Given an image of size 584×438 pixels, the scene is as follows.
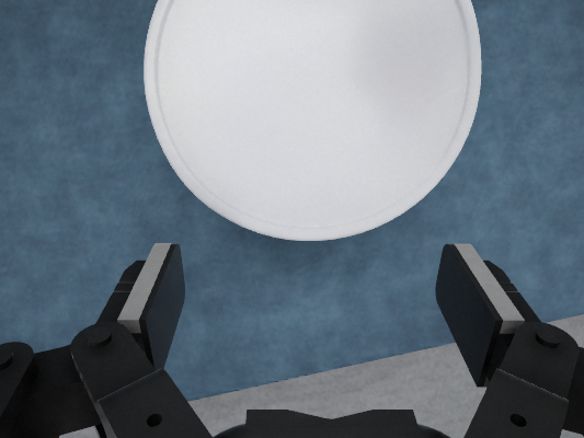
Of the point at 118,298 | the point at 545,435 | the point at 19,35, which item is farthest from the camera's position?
the point at 19,35

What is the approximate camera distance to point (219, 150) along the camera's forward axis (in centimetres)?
13.5

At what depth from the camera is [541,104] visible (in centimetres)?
20.7

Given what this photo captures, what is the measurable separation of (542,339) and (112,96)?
19.3 cm

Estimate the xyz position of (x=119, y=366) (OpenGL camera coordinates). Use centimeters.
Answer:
(-3.5, -3.0, -9.0)

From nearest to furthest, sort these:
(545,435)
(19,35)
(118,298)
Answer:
1. (545,435)
2. (118,298)
3. (19,35)

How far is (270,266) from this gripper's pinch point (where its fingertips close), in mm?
67

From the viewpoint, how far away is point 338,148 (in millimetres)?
135

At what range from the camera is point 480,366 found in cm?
11.3

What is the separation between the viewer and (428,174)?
0.135 m

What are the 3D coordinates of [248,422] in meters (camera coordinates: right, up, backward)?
(-0.008, -0.037, -0.081)

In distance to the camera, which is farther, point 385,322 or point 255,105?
point 385,322

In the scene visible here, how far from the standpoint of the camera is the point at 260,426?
81mm

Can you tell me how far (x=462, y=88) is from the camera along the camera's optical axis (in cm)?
13.4

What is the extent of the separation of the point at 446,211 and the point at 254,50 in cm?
12.1

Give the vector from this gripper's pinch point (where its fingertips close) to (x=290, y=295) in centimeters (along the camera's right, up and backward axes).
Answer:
(-0.6, -2.2, -6.5)

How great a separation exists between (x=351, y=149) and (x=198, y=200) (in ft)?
0.317

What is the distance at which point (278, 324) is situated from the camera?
21.2 centimetres

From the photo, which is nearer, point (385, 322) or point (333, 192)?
point (333, 192)

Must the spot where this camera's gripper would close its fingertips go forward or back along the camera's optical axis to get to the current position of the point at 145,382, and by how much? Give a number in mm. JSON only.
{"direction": "back", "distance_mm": 66}

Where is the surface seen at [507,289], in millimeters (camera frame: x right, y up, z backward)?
(58, -19, -122)

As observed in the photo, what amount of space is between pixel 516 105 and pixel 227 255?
0.149 meters

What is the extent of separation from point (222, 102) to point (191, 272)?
100 mm

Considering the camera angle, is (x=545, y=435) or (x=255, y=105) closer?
(x=545, y=435)

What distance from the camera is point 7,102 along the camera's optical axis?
20.6 centimetres

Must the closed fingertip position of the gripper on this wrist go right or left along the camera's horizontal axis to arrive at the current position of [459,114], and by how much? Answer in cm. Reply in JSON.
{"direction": "right", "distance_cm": 4.4}

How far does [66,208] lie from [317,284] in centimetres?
12.3
